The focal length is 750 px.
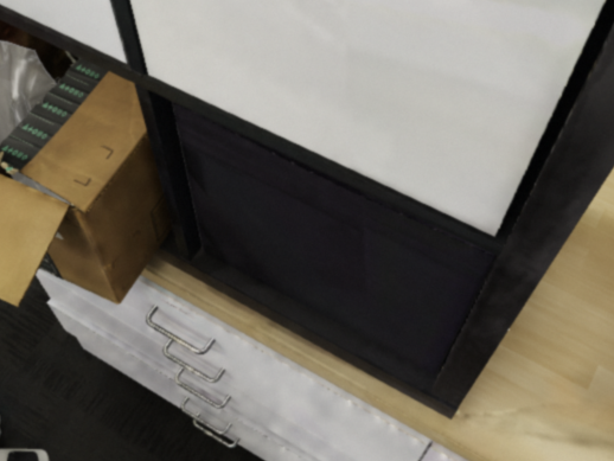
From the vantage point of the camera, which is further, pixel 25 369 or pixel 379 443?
pixel 25 369

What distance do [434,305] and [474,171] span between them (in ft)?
0.82

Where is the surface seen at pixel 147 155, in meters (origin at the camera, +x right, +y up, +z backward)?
(-0.172, 0.081, -0.811)

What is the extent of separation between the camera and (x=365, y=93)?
0.53 metres

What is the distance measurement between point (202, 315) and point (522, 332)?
421mm

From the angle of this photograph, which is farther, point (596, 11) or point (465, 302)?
point (465, 302)

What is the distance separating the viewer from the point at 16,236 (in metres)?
0.73

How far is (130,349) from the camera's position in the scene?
4.725ft

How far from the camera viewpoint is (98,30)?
2.118 feet

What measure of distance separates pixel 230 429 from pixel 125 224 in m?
0.77

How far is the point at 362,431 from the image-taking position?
3.414ft

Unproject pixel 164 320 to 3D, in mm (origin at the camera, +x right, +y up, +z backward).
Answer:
(-216, -136, -1136)

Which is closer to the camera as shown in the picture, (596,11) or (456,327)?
(596,11)

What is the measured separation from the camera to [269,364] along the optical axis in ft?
3.37

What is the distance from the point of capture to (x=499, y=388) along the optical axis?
93.5 cm

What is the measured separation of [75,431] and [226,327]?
910mm

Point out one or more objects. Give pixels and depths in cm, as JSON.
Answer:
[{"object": "counter drawer", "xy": [277, 446], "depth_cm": 137.6}]

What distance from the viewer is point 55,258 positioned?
0.90 m
